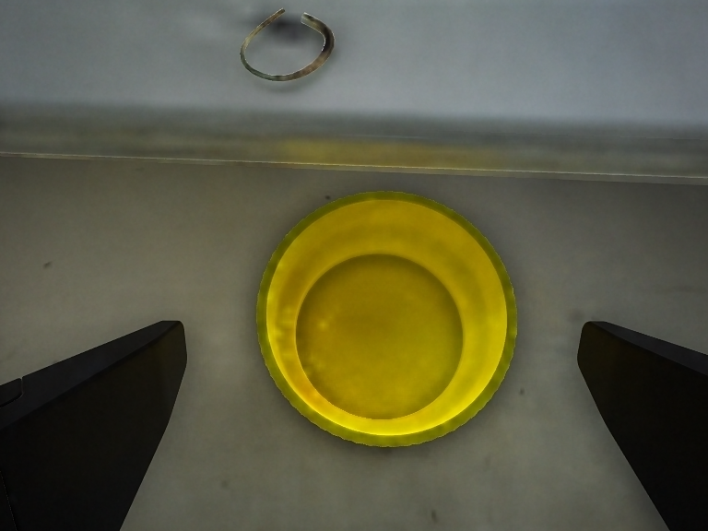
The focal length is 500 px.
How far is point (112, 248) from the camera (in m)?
0.152
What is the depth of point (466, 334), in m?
0.134
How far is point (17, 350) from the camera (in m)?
0.142
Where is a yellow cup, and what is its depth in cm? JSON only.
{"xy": [383, 337], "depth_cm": 14.1}
